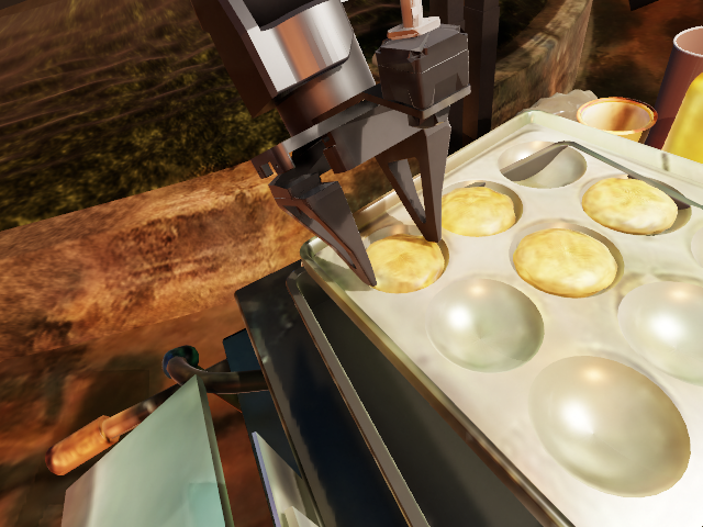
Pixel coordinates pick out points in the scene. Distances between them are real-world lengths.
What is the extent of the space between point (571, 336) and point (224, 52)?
0.786 ft

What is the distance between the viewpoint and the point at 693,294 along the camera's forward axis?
0.735ft

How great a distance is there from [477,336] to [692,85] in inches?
11.40

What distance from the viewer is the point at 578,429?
0.199 meters

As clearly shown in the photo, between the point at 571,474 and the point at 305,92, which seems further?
the point at 305,92

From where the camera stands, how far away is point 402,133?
0.717ft

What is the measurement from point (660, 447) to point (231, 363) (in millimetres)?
355

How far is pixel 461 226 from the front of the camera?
11.16 inches

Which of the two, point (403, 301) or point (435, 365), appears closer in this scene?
point (435, 365)

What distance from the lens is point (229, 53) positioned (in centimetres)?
21.3

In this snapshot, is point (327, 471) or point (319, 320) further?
point (319, 320)

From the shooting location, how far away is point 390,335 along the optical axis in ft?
0.765

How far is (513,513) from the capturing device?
202 millimetres

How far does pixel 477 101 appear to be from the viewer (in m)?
1.056

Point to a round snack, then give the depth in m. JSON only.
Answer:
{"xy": [460, 220], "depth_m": 0.286}

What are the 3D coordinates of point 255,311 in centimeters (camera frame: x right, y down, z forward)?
(-7.8, 3.9, 32.8)

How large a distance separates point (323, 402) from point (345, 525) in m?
0.071

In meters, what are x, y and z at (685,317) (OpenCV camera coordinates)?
(0.186, 0.030, 0.225)
